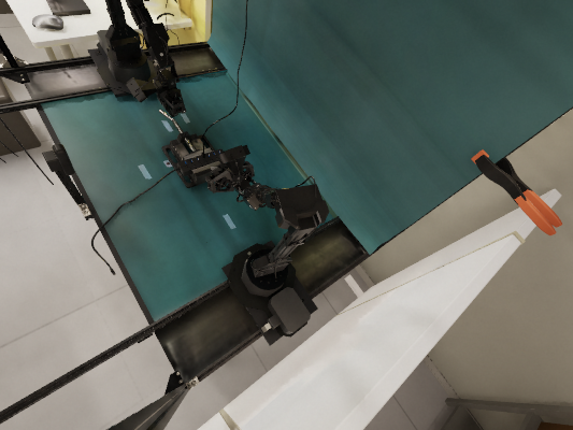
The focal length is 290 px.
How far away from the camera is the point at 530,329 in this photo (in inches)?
42.91

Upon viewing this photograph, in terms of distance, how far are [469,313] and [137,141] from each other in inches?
61.55

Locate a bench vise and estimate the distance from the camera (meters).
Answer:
(180,147), 1.071 meters

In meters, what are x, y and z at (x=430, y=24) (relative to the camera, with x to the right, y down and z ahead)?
(0.317, -0.418, 0.619)

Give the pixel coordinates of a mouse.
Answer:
[41,18]

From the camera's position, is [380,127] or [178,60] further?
[178,60]

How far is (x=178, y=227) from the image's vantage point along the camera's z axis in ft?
3.165

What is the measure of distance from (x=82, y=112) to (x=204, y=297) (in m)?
0.785

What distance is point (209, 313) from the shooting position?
871 mm

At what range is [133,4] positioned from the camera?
0.859 meters

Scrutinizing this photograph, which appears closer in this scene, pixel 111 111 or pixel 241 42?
pixel 111 111

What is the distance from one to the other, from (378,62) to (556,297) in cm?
101.3

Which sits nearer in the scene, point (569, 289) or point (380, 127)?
point (380, 127)

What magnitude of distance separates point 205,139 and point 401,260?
112.7 cm

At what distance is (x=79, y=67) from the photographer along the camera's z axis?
1173 millimetres

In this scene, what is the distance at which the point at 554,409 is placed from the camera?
43.08 inches

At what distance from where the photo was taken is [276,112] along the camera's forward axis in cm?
121.1

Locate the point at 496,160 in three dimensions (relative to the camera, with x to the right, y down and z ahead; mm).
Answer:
(460, -119, 607)

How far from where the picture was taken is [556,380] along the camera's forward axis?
42.73 inches
